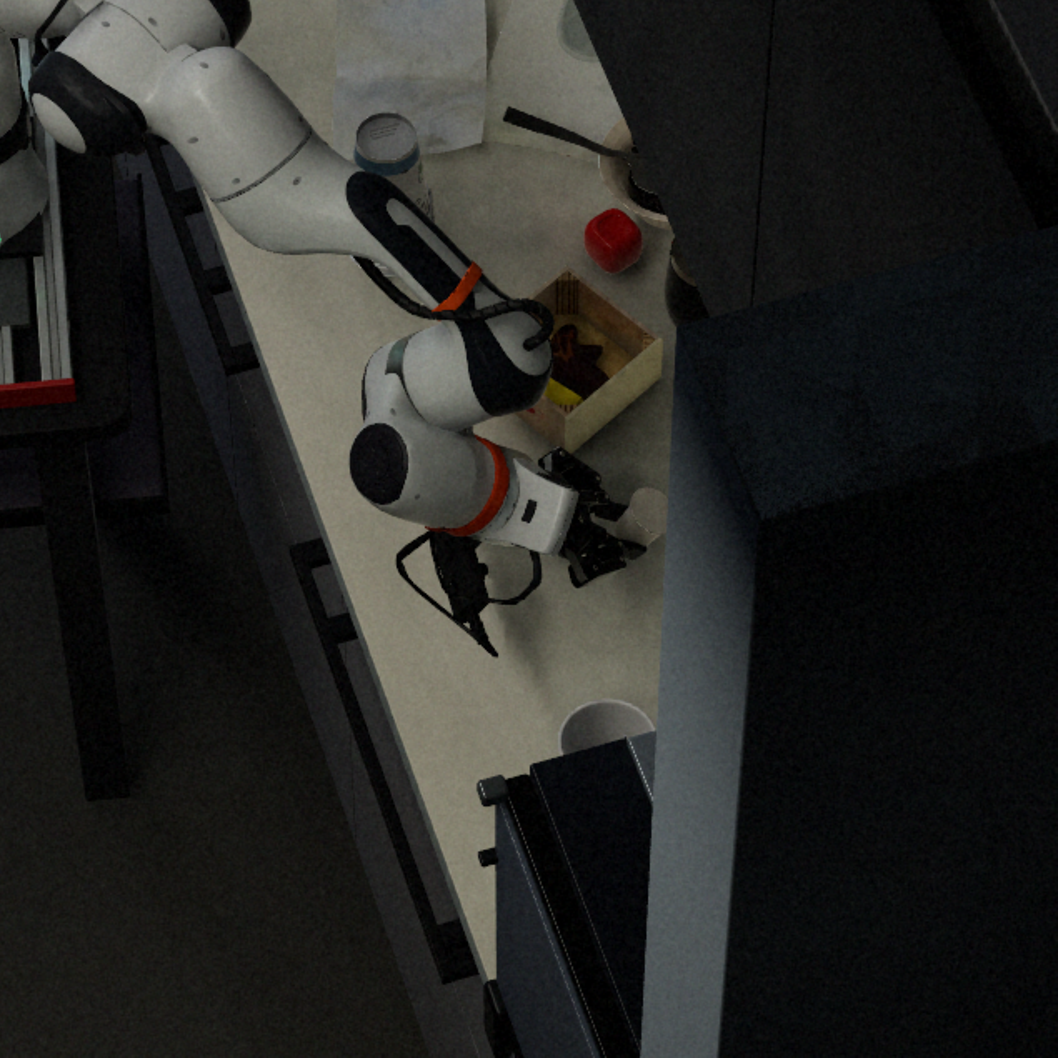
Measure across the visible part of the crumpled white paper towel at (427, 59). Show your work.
Physical span ≈ 15.2 cm
Edges: (336, 59), (486, 59)
Span in the image = 486 − 336 = 150 px
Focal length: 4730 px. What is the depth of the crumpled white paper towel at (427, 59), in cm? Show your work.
Distance = focal length × physical span ÷ span in the image = 4730 × 15.2 ÷ 150 = 479.3 cm
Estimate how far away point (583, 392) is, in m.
4.57
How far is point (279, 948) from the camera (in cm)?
515.5
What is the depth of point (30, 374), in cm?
464.3
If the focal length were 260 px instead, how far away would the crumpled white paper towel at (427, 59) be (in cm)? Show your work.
Distance = focal length × physical span ÷ span in the image = 260 × 15.2 ÷ 150 = 26.3 cm
